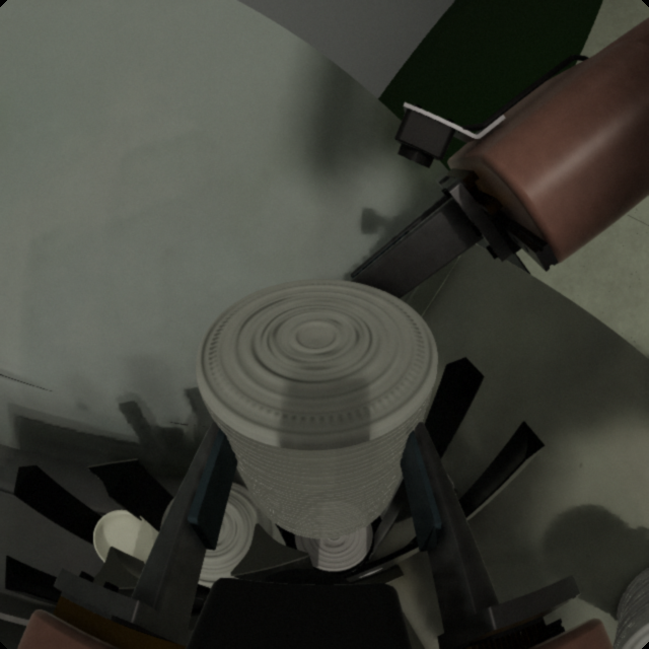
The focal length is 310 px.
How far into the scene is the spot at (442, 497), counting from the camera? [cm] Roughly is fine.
8 cm.
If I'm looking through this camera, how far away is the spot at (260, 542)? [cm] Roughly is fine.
16 cm.
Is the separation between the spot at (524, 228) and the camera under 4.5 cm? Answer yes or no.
No.
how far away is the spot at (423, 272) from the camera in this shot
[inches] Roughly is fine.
6 in.
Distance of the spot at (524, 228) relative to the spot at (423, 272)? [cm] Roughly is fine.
6 cm.
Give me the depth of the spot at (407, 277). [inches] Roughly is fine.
6 in.
